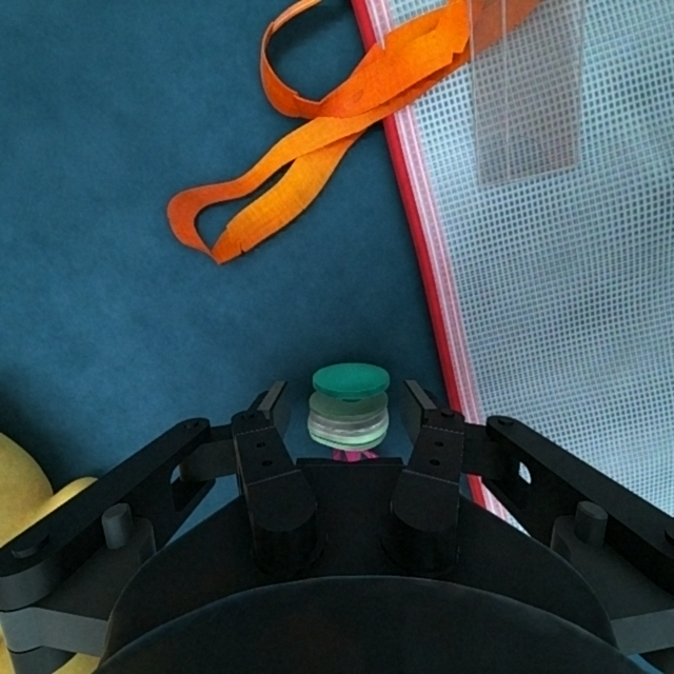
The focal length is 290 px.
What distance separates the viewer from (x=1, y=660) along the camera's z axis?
0.133 meters

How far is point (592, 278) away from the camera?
0.478 ft

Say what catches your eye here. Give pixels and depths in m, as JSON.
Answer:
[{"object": "colourful feather shuttlecock", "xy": [335, 404], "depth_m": 0.137}, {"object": "clear card holder", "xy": [542, 35], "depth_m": 0.122}, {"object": "orange neck ribbon", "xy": [402, 81], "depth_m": 0.127}]

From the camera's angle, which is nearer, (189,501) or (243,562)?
(243,562)

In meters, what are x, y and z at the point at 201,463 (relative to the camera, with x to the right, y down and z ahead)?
(-0.047, 0.044, 0.099)

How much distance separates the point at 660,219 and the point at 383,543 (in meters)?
0.194

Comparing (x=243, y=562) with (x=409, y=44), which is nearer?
(x=243, y=562)

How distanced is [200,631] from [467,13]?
0.658 ft

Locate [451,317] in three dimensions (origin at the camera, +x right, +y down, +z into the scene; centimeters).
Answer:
(6.1, -1.0, 15.2)

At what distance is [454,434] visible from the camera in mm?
84

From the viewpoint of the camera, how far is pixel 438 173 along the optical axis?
0.139 metres

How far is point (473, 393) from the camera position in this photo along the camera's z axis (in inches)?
6.30

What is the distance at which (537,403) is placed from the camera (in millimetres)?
160

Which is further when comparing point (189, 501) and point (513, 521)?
point (513, 521)

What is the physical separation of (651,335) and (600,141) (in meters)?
0.102

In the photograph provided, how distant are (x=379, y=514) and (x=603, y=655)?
4.5cm

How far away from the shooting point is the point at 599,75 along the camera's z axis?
129mm

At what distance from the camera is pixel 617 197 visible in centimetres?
13.7
